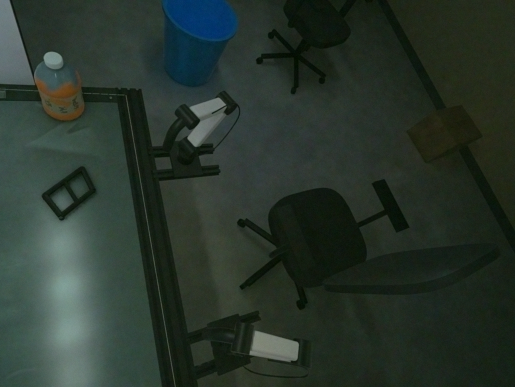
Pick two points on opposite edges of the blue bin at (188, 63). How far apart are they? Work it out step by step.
Physical size ≈ 41.6 cm
Edges: (163, 43), (227, 43)
Size in pixels = 227 − 163 = 64 px
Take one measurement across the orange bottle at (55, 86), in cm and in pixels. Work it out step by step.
Physical size ≈ 11.6 cm
Edges: (39, 92), (80, 79)
Size in pixels = √((80 − 39)² + (92 − 79)²) = 43 px
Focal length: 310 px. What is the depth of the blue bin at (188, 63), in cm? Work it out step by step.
Depth = focal length × physical size ÷ size in pixels = 310 × 41.6 ÷ 64 = 201.5 cm
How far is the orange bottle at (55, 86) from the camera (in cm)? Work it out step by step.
Depth = focal length × physical size ÷ size in pixels = 310 × 11.6 ÷ 43 = 83.6 cm
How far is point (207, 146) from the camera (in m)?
1.17
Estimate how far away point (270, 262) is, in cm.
178.5
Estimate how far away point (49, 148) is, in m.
0.95
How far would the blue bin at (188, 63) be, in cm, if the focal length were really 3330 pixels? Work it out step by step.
Depth = focal length × physical size ÷ size in pixels = 3330 × 41.6 ÷ 64 = 2164.5 cm
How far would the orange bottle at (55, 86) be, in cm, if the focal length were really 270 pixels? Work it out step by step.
Depth = focal length × physical size ÷ size in pixels = 270 × 11.6 ÷ 43 = 72.8 cm
